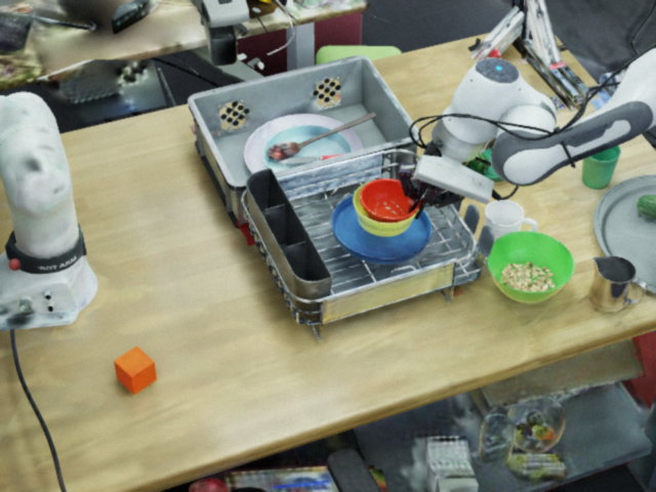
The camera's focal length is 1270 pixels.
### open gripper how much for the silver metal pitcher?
0.10m

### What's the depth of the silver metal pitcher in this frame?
2.28m

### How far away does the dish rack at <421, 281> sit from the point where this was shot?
2.25m

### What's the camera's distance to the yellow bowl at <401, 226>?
2.25m

